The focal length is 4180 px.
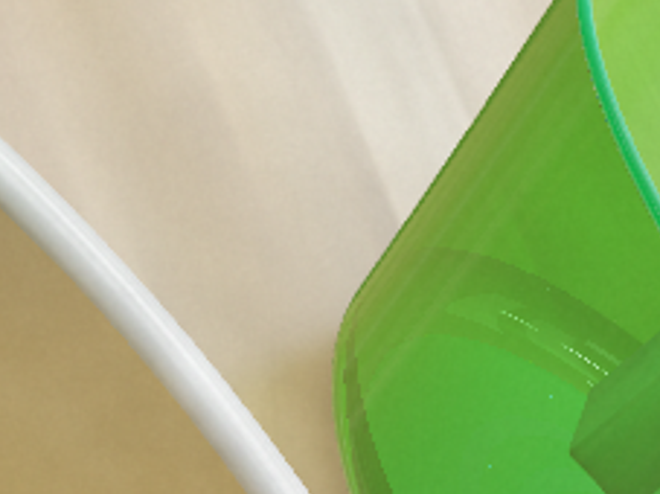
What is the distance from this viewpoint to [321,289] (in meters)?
0.418

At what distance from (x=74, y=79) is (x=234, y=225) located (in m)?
0.021

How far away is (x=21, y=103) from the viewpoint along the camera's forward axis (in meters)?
0.395

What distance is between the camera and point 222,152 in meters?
0.422

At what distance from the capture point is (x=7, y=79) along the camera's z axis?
39.6 cm

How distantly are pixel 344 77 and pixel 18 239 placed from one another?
0.965 ft

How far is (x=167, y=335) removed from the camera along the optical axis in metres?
0.169

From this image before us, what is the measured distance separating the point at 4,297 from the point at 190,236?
0.233 meters

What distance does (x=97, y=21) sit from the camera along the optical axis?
0.421m

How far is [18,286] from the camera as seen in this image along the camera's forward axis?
0.169m

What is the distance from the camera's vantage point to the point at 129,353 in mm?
169

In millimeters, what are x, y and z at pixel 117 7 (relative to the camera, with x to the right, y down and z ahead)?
(-22, -24, 427)

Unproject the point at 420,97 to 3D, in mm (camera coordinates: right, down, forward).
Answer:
(10, -17, 475)

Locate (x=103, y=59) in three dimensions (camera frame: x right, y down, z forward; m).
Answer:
(-0.022, -0.019, 0.416)

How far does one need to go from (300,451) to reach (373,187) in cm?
6.3

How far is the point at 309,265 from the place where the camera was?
16.52 inches

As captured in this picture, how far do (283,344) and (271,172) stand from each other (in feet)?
0.102
